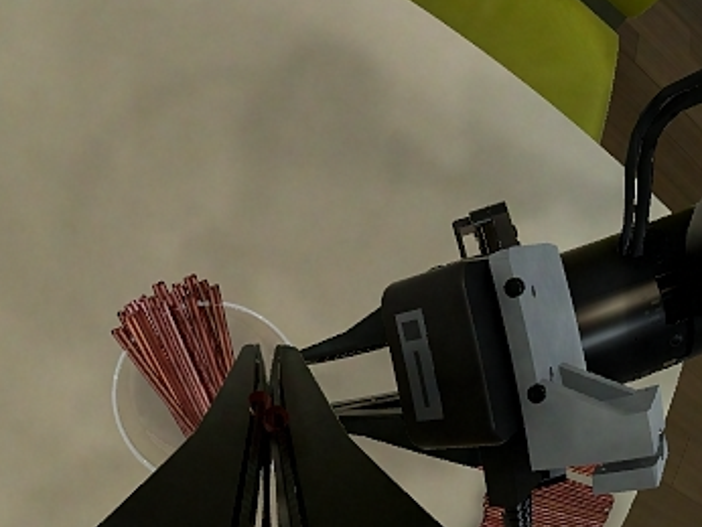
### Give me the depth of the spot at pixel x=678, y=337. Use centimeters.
15.8

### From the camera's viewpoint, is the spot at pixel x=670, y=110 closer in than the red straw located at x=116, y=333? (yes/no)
Yes.

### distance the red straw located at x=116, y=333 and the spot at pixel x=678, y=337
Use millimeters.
219

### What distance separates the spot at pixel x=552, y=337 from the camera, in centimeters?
12.1

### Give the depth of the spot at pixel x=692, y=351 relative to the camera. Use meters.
0.163

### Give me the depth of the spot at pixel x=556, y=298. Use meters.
0.130

